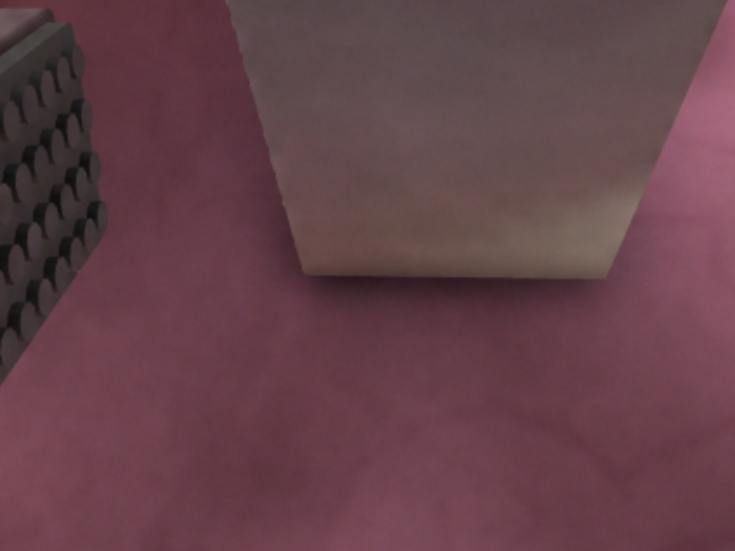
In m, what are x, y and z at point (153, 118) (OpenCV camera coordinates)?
(-0.038, -0.028, 0.188)

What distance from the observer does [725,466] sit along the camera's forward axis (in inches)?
6.44

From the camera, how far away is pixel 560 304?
17.4 cm

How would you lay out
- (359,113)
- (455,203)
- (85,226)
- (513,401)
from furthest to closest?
(513,401), (455,203), (359,113), (85,226)

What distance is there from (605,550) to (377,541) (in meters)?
0.035

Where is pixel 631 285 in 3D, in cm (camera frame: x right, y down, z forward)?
(4.5, 0.2, 17.5)

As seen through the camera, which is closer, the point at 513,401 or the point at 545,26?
the point at 545,26

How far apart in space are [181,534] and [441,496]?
0.040m

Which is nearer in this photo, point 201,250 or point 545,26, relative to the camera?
point 545,26

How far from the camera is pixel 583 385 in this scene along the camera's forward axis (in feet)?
0.554

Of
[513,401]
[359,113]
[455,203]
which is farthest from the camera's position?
[513,401]

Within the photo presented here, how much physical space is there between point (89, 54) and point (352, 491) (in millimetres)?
94

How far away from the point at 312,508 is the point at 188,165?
64 mm

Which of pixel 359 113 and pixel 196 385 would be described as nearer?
pixel 359 113

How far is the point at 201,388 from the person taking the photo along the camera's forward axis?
0.170 m

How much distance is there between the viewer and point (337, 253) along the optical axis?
0.165 m

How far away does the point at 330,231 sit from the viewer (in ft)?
0.515

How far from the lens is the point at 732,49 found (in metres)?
0.192

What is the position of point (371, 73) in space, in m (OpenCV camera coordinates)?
(0.001, -0.023, 0.117)

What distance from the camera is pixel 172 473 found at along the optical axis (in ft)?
0.541

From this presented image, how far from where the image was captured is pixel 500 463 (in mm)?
164

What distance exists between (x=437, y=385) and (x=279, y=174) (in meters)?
0.049
